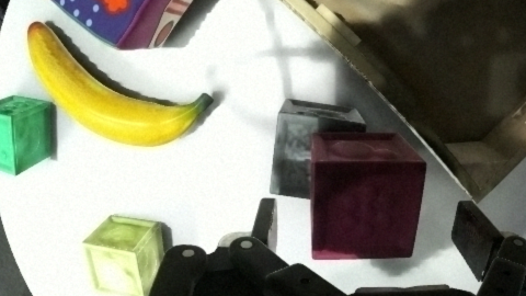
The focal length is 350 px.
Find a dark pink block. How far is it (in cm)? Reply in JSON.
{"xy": [365, 180], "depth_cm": 16.4}
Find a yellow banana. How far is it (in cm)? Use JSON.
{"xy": [127, 129], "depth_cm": 23.9}
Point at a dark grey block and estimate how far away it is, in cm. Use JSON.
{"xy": [285, 181], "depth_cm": 22.5}
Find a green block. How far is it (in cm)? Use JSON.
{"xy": [14, 151], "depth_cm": 23.5}
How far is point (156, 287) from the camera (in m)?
0.09
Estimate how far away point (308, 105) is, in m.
0.25
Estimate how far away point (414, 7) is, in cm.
22.3
